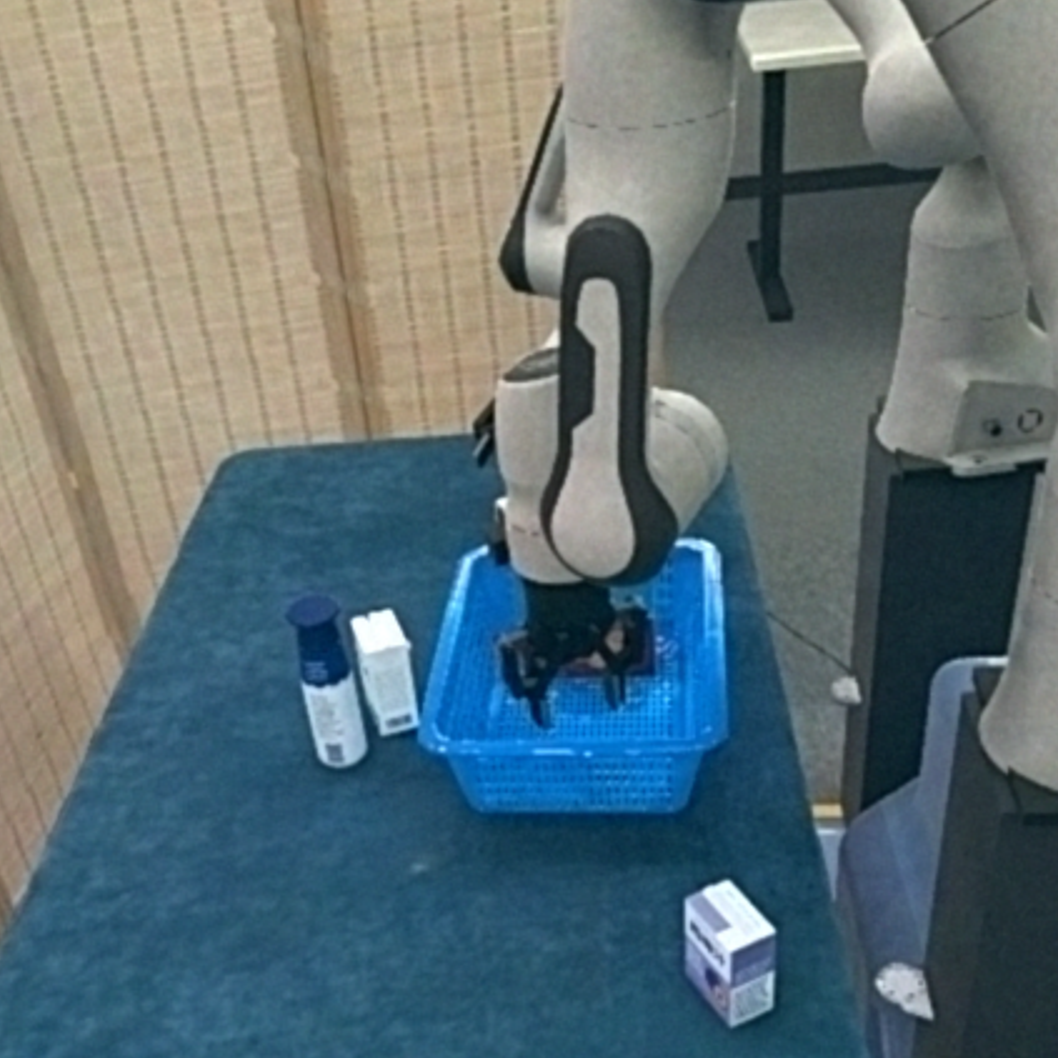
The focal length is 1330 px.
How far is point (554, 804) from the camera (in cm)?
119.8
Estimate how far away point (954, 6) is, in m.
0.69
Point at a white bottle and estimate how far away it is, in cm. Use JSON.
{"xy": [341, 741], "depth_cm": 127.8}
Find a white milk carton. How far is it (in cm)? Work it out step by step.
Position in the image: (383, 701)
Edge pixels: (376, 613), (399, 730)
Size in pixels = √((399 − 376)² + (730 − 613)²) = 119 px
Physical size ≈ 12.0 cm
Distance from the camera = focal length × physical size ÷ size in pixels = 1330 × 12.0 ÷ 119 = 134.1 cm
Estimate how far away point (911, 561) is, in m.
1.37
